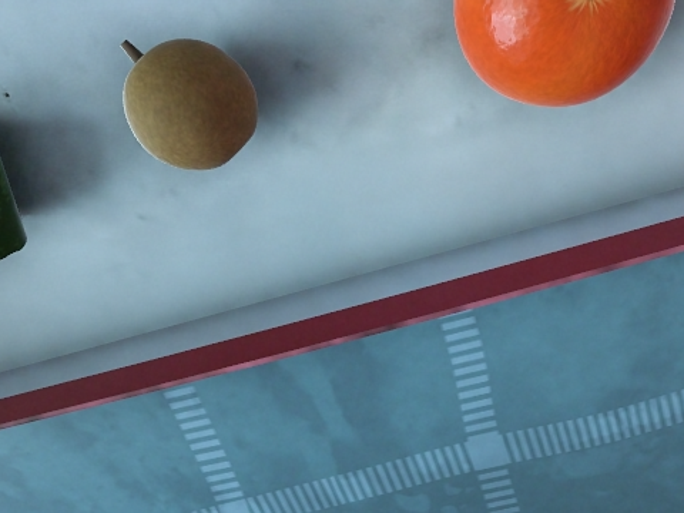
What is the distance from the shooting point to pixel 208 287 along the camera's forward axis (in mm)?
167

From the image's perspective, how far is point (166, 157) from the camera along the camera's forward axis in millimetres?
126

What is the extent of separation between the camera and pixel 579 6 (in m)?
0.098

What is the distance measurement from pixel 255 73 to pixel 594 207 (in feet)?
0.313

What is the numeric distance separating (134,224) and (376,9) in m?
0.086

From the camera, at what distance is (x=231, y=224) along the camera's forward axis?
0.523 feet

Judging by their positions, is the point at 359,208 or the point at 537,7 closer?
the point at 537,7

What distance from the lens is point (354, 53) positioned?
0.140 metres

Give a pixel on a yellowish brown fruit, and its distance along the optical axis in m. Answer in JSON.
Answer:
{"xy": [174, 116], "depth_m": 0.118}

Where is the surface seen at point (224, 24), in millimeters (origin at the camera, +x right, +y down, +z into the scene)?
(-28, -56, 140)

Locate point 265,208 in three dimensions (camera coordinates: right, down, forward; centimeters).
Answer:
(-2.0, -1.3, 15.7)

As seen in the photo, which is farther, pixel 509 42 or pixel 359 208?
pixel 359 208

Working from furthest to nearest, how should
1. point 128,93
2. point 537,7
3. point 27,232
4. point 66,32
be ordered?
point 27,232, point 66,32, point 128,93, point 537,7

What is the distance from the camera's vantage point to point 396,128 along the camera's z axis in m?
0.146

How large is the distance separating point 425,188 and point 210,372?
0.236 ft

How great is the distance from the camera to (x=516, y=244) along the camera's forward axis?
0.484 feet

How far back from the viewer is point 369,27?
137 millimetres

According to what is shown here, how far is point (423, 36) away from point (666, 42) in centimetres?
5.9
